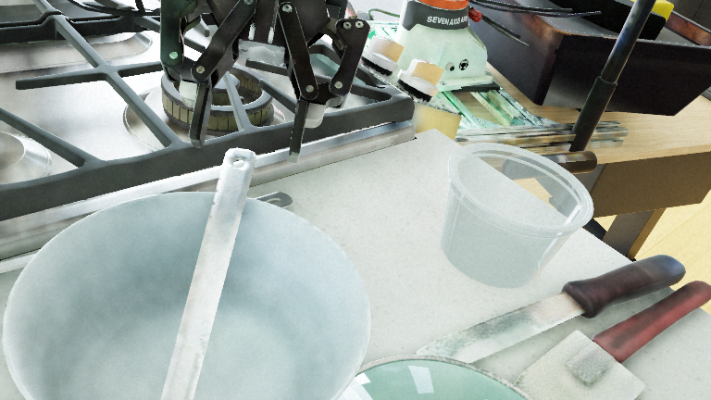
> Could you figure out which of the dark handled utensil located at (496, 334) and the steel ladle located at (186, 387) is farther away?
the dark handled utensil
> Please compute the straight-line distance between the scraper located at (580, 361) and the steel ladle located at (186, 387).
10.5 inches
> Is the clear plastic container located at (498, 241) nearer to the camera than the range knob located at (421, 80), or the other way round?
the clear plastic container
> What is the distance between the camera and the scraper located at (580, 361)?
15.2 inches
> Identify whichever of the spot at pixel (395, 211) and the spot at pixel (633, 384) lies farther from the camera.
the spot at pixel (395, 211)
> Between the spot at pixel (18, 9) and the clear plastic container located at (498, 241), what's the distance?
24.3 inches
